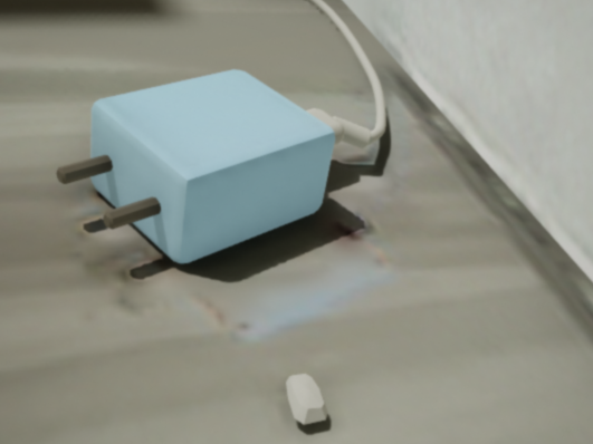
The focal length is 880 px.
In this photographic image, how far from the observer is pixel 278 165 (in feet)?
0.642

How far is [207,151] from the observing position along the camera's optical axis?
0.617ft

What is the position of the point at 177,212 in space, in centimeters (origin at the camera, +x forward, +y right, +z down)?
(18.6, -2.5, -0.2)

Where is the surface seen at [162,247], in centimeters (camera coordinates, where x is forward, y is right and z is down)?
(19.5, -3.0, 0.6)

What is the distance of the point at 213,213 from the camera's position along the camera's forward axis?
7.48 inches

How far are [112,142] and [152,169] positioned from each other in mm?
16

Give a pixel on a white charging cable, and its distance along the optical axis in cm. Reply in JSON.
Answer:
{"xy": [351, 132], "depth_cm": 23.0}

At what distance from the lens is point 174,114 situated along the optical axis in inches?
7.80

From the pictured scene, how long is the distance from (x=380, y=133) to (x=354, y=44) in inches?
2.58

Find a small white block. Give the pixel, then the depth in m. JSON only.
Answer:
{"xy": [303, 408], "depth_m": 0.163}

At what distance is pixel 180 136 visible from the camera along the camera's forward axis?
0.191m

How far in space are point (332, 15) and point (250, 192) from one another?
0.138m

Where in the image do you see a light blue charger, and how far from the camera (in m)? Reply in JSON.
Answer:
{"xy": [245, 166], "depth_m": 0.189}

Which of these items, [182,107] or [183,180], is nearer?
[183,180]

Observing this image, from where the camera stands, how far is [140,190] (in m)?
0.194

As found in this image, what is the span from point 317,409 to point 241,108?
0.249 ft

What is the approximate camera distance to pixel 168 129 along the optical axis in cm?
19.3

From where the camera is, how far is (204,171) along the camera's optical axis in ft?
0.600

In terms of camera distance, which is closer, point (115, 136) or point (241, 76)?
point (115, 136)
